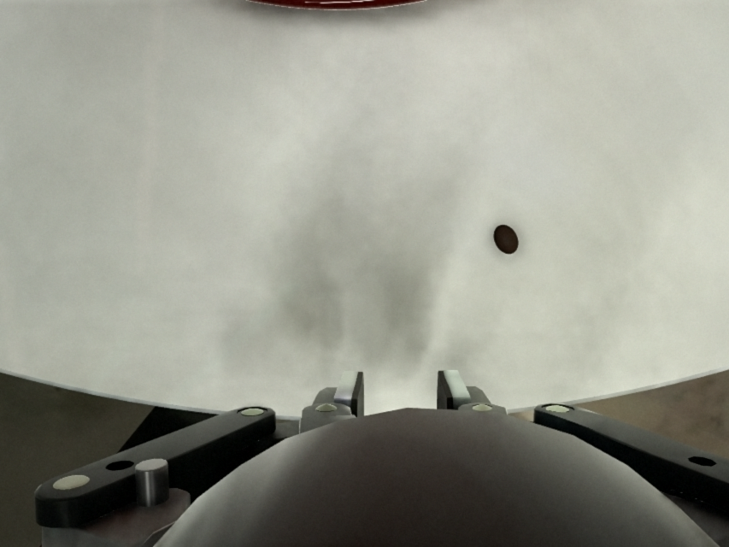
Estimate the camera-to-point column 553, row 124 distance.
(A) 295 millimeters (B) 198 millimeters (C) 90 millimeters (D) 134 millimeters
(B)
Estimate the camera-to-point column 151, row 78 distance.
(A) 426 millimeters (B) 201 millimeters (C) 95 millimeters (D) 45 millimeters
(B)
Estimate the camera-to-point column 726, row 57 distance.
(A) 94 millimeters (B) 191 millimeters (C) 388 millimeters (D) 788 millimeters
(B)
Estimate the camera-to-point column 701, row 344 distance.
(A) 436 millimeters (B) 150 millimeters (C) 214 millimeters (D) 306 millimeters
(C)
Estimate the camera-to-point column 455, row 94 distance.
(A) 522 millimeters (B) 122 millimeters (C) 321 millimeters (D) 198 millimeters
(D)
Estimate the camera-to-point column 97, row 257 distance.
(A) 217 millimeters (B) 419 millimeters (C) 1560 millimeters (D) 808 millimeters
(A)
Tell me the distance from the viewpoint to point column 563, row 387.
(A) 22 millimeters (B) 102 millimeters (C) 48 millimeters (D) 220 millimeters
(D)
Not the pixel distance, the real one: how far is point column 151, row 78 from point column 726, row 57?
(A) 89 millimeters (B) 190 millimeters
(B)
